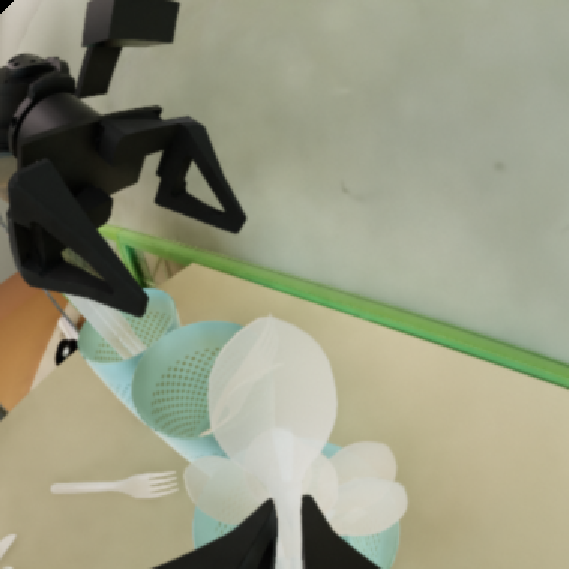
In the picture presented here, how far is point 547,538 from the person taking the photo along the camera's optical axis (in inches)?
4.08

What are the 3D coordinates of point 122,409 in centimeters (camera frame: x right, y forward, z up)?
(-17.8, 26.4, -13.0)

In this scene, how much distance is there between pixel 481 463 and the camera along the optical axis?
0.611 feet

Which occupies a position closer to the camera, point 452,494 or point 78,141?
point 78,141

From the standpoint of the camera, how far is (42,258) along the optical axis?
4.30 inches

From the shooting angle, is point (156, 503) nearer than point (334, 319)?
Yes

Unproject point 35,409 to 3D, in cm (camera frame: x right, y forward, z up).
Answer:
(-32.1, 25.3, -14.7)

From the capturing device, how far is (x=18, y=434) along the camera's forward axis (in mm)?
220

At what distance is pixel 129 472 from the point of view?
206mm

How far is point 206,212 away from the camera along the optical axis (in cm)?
19.0

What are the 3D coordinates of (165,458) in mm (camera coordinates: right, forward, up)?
(-112, 220, -155)

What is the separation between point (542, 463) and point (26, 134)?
0.49 m

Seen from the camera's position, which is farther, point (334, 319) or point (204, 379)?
point (334, 319)

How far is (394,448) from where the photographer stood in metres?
0.22

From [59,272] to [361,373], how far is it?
10.99 inches

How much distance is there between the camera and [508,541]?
0.388 ft

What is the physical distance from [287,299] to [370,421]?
0.678 feet

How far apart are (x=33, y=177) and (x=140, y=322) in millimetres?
203

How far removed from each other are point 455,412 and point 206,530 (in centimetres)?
25.0

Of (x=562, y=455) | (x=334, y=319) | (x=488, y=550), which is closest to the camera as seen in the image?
(x=488, y=550)

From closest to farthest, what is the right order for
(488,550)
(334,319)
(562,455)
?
(488,550), (562,455), (334,319)

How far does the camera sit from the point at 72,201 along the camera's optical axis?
93 millimetres

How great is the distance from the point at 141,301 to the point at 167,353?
10.5cm
